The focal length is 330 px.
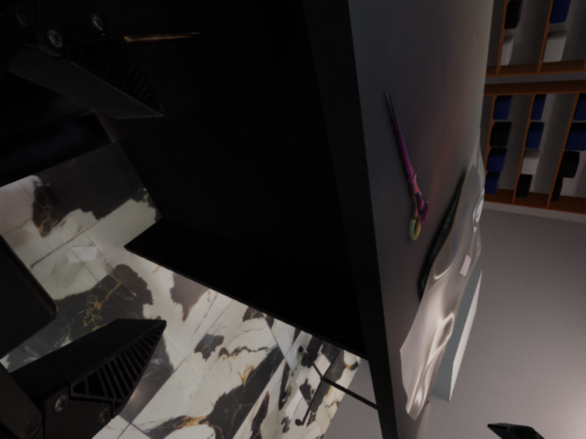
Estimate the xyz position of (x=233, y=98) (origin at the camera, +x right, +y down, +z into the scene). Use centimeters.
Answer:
(-13.2, -26.7, 72.2)

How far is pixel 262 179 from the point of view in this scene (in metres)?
0.83

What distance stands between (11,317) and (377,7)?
3.493 feet

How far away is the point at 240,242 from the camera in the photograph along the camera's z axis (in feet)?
3.61

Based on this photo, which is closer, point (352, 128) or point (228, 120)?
point (352, 128)

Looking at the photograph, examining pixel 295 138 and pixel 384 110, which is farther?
pixel 295 138

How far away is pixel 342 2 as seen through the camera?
0.15m

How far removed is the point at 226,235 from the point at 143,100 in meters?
1.01

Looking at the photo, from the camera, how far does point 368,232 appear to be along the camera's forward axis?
9.42 inches

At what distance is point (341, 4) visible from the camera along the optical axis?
6.11 inches

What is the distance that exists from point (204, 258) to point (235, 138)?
0.45 m

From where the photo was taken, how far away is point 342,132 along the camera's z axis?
199mm

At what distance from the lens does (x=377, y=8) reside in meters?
0.18

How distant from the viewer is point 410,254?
327 millimetres

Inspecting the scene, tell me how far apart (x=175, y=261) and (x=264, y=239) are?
13.01 inches

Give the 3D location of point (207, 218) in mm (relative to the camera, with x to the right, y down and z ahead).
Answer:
(-296, -4, 1138)

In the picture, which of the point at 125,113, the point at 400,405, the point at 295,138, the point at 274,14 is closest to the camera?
the point at 125,113
